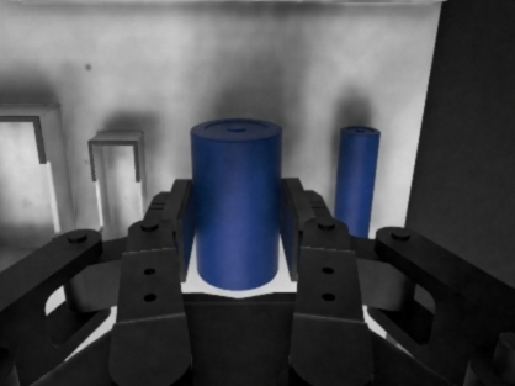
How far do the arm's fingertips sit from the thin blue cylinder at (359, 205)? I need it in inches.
1.9 inches
